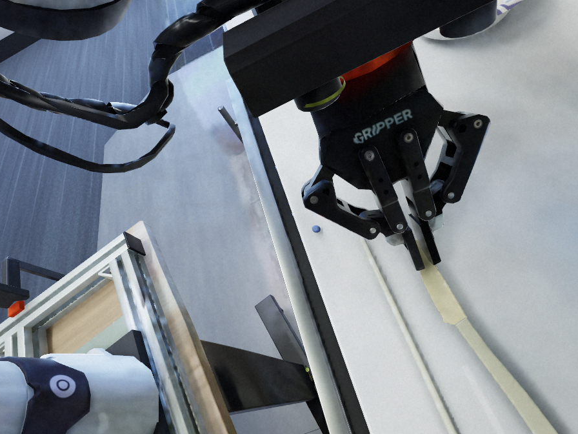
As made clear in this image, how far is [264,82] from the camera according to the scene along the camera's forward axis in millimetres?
103

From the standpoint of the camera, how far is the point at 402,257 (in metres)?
0.274

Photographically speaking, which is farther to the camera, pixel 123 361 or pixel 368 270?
pixel 123 361

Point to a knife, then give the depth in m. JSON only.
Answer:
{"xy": [437, 283], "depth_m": 0.236}

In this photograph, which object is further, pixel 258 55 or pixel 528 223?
pixel 528 223

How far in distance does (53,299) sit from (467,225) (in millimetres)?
604

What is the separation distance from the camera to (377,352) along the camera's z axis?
9.77 inches

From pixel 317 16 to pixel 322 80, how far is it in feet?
0.061

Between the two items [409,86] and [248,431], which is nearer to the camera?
[409,86]

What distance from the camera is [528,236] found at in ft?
0.808

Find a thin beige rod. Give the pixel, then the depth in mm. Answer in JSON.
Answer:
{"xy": [428, 378], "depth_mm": 224}

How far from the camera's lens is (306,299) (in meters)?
0.342

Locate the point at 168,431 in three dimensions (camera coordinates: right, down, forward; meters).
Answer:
(-0.138, 0.245, 0.376)

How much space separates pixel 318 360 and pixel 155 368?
0.790ft

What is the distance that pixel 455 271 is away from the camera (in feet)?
0.833

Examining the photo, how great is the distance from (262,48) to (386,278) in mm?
222

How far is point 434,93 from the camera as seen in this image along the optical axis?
34.0 cm

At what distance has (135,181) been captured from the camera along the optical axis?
6.112 feet

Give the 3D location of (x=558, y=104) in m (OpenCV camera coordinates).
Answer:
(0.251, -0.104, 0.285)
